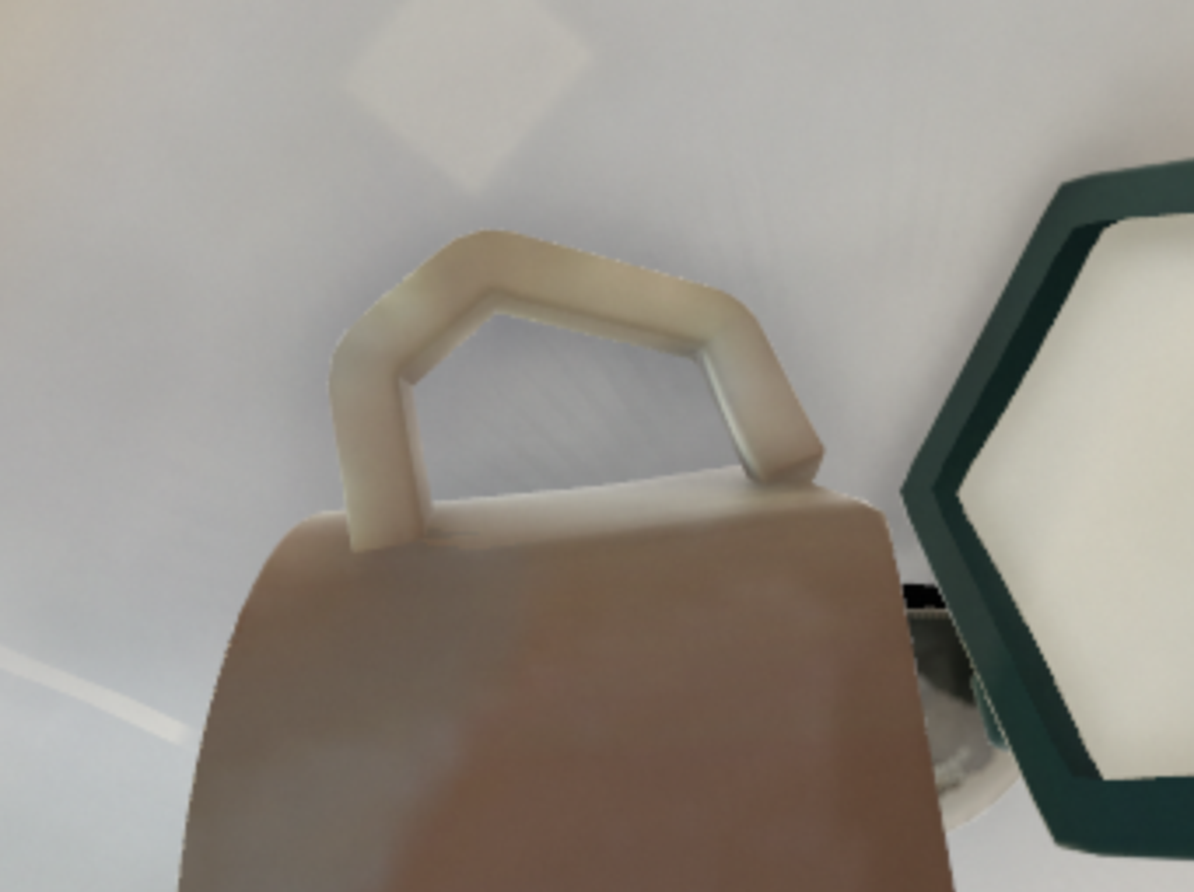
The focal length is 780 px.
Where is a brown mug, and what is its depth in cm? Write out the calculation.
Location: (488, 795)
Opposite edges: (207, 722), (923, 722)
Apparent span = 923 - 207 = 716 px
Physical span ≈ 6.9 cm
Depth = focal length * physical span / apparent span = 780 * 6.9 / 716 = 7.5 cm
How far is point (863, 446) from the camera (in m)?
0.14
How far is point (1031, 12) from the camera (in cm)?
11.2
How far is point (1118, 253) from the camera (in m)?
0.12
